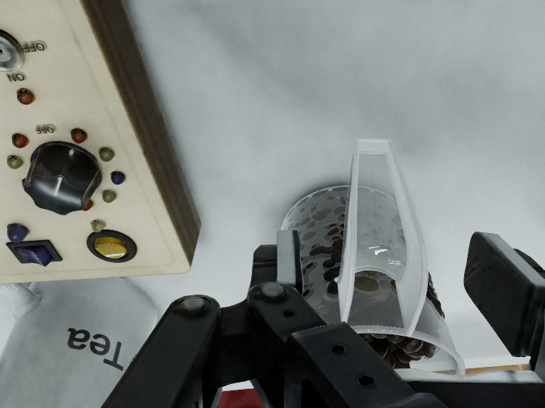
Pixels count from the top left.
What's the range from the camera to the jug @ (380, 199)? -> 0.183 metres
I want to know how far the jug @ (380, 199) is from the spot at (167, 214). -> 0.092 metres
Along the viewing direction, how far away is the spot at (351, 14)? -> 0.180 metres
